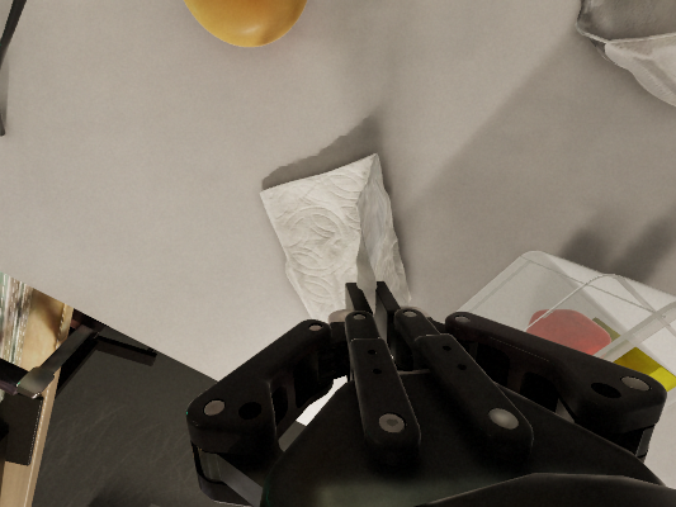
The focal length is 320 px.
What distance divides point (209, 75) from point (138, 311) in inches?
8.27

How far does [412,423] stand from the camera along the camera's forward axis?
7.2 centimetres

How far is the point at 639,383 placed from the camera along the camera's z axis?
0.301 feet

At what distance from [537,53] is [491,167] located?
76mm

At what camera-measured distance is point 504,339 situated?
113mm

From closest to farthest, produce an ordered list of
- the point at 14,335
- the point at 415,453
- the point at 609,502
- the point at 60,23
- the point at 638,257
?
the point at 609,502 < the point at 415,453 < the point at 60,23 < the point at 638,257 < the point at 14,335

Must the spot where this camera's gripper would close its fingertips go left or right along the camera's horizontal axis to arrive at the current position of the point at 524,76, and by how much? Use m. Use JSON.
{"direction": "right", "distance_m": 0.113}

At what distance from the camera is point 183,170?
0.754 ft

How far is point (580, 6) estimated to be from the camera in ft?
0.706

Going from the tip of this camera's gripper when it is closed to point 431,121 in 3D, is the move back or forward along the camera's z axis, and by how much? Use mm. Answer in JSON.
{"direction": "forward", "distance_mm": 60}

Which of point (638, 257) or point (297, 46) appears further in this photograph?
point (638, 257)

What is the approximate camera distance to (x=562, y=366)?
9.9 cm

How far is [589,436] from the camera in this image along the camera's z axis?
0.078 metres

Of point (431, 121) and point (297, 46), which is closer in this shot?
point (297, 46)

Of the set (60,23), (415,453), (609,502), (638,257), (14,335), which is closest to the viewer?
(609,502)

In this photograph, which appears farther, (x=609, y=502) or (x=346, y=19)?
(x=346, y=19)

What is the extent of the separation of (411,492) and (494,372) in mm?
76

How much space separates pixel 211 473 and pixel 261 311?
21.3 centimetres

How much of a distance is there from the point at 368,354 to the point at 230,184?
18.8 centimetres

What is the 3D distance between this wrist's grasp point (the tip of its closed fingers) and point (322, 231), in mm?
96

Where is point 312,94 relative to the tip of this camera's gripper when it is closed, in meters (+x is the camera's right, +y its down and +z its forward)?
(-0.032, -0.135, 0.044)

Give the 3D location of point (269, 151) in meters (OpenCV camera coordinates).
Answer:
(-0.052, -0.075, 0.231)

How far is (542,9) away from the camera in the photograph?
213 mm

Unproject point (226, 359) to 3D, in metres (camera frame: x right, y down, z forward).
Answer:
(-0.113, 0.107, 0.310)

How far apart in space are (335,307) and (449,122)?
6.68 inches

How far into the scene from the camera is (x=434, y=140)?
24.0cm

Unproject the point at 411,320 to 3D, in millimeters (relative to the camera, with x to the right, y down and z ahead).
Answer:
(27, 26, 125)
